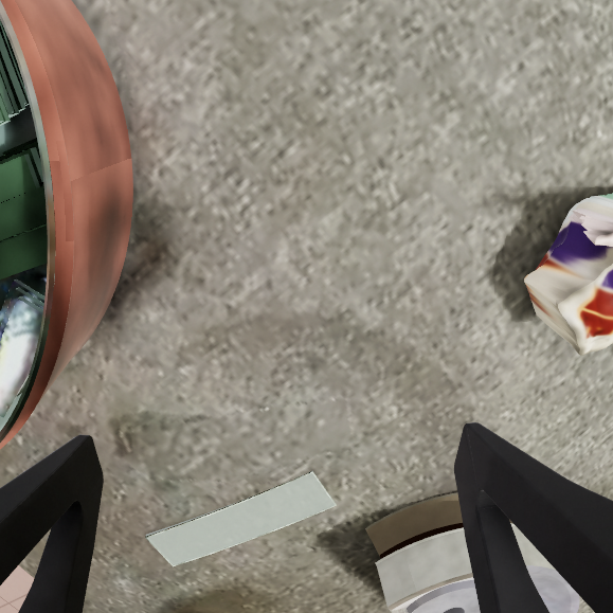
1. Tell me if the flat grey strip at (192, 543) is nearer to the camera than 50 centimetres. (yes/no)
Yes.
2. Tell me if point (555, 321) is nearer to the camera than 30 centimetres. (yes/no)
Yes.
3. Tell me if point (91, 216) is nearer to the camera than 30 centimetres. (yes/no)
Yes.
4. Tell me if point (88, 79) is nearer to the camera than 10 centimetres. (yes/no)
No.
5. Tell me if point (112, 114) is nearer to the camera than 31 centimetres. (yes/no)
Yes.
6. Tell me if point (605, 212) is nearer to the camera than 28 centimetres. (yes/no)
Yes.
